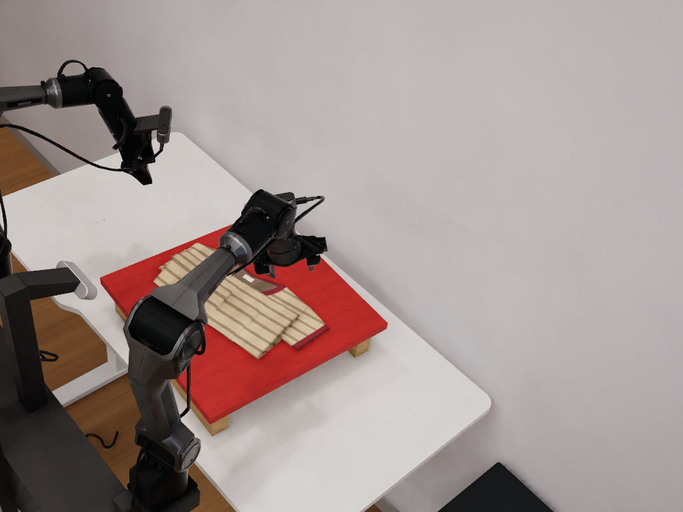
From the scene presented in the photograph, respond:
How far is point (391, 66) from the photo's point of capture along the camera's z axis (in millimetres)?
1708

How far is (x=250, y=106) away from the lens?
214.1cm

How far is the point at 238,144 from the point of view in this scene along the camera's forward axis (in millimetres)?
2257

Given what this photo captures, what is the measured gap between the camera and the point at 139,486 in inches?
55.47

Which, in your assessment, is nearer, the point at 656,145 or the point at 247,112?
the point at 656,145

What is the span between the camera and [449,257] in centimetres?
181.5

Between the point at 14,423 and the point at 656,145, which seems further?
the point at 14,423

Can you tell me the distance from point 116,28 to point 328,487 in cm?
153.3

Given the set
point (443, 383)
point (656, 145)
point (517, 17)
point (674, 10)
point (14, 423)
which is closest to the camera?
point (674, 10)

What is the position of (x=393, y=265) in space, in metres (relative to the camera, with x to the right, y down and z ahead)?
(0.120, 0.022, 1.973)

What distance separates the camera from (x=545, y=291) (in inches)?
64.84

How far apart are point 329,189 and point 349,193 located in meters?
0.074

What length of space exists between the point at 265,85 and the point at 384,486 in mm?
982

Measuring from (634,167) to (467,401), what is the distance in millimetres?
698

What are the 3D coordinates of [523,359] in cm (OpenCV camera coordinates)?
(38.0, 21.7, 177.4)

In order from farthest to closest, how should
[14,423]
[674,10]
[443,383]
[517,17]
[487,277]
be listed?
[443,383]
[487,277]
[14,423]
[517,17]
[674,10]

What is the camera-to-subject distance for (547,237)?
1585 mm

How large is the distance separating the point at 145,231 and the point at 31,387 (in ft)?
2.205

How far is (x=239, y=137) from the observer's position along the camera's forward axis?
2.239 m

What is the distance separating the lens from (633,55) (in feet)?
4.281

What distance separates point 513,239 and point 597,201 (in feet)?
0.733

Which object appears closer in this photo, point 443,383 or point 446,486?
point 443,383

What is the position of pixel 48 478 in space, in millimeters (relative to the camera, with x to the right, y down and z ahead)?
(-510, 387, 1476)
